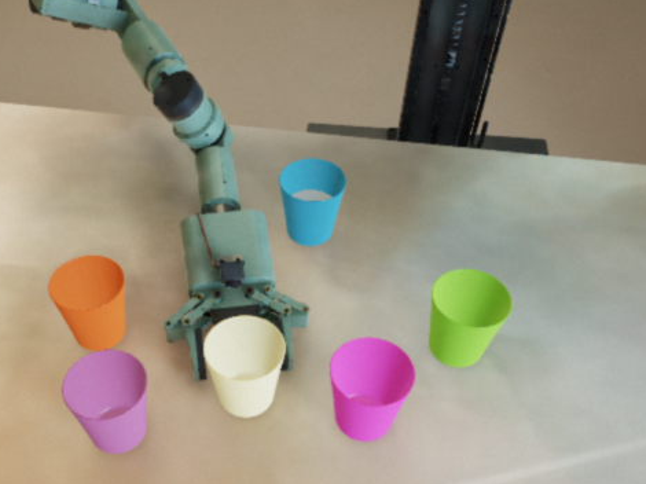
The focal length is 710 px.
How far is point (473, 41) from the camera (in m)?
1.30
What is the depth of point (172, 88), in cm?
82.7
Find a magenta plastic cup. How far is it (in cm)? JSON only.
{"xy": [369, 374], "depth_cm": 71.6}
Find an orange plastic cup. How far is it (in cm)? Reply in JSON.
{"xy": [88, 307], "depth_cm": 80.6}
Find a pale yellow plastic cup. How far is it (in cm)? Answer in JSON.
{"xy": [241, 340], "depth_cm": 72.5}
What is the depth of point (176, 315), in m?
0.75
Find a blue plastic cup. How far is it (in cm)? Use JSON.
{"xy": [303, 202], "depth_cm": 81.0}
